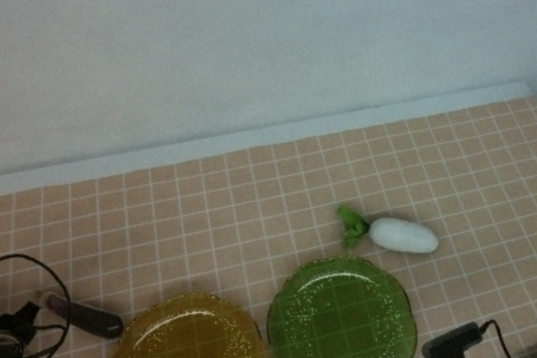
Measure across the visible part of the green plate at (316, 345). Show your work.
Actual size ≈ 24.7 cm
Opposite edges: (269, 353), (411, 311)
Size in pixels = √((411 − 269)² + (353 − 311)²) = 148 px
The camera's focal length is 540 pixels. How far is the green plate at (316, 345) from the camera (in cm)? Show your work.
Depth = focal length × actual size / size in pixels = 540 × 24.7 / 148 = 90.1 cm
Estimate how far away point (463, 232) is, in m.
1.052
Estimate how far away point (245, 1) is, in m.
0.844
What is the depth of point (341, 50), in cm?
100.5
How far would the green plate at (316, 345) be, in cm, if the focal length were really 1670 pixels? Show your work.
Depth = focal length × actual size / size in pixels = 1670 × 24.7 / 148 = 278.7 cm
